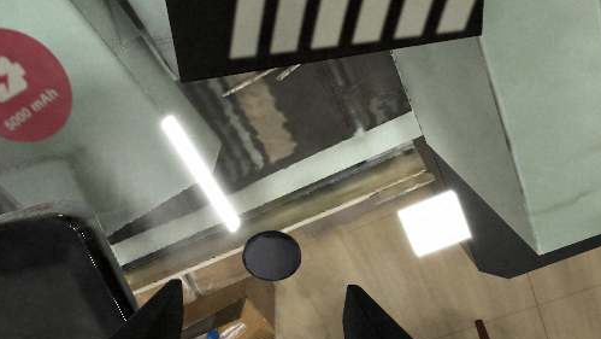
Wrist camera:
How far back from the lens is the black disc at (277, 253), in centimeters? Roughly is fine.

13 centimeters

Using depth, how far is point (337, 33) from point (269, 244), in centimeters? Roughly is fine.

7 centimeters

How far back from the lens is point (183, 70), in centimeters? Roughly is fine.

8 centimeters

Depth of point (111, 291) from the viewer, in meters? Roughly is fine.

0.12 meters

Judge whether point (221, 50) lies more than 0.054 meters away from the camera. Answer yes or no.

yes

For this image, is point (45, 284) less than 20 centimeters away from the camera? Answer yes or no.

yes

